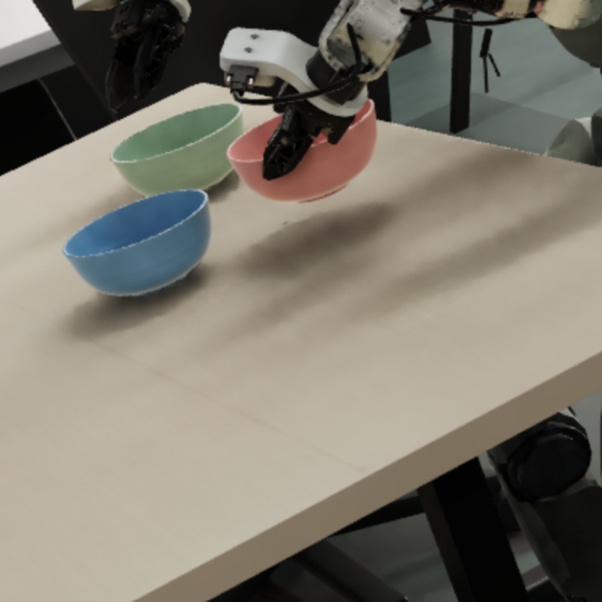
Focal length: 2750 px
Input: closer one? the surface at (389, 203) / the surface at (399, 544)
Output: surface at (389, 203)
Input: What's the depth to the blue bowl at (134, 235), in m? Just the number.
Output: 2.41
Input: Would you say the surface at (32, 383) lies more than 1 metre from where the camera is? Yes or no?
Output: Yes
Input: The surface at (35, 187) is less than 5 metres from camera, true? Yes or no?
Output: Yes
